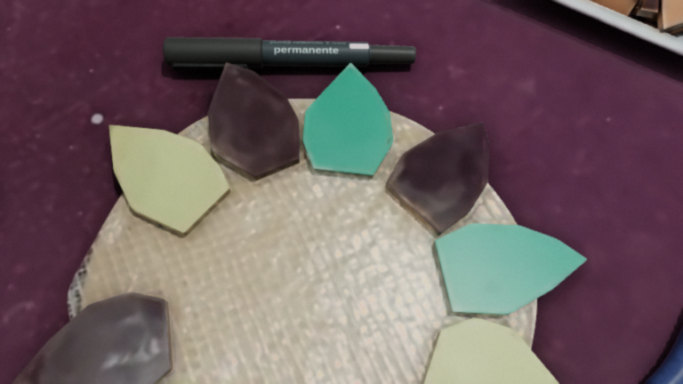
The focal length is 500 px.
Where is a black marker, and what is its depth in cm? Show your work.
Location: (210, 58)
Edges: (163, 53), (415, 53)
Span in pixels = 415 − 163 = 252 px
True span ≈ 13.7 cm
Distance = focal length × true span ÷ span in pixels = 500 × 13.7 ÷ 252 = 27.2 cm
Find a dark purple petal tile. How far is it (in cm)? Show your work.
Location: (444, 190)
Edges: (420, 143), (478, 197)
Span in pixels = √((478 − 420)² + (197 − 143)²) = 79 px
True span ≈ 4.0 cm
Distance = focal length × true span ÷ span in pixels = 500 × 4.0 ÷ 79 = 25.3 cm
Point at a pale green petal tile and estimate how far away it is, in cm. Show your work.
Location: (170, 187)
Edges: (127, 200), (189, 138)
Span in pixels = √((189 − 127)² + (200 − 138)²) = 88 px
True span ≈ 4.2 cm
Distance = focal length × true span ÷ span in pixels = 500 × 4.2 ÷ 88 = 23.9 cm
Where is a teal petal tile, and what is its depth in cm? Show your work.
Location: (509, 257)
Edges: (438, 267), (570, 273)
Span in pixels = √((570 − 438)² + (273 − 267)²) = 132 px
True span ≈ 6.1 cm
Distance = focal length × true span ÷ span in pixels = 500 × 6.1 ÷ 132 = 23.1 cm
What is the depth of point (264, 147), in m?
0.251
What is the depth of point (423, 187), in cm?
24.6
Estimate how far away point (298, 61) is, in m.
0.277
